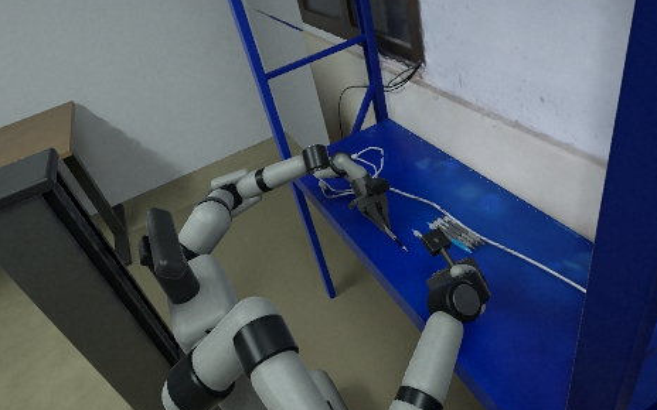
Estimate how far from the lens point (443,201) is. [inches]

46.4 inches

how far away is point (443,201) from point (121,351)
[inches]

32.1 inches

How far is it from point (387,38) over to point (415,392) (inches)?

43.8 inches

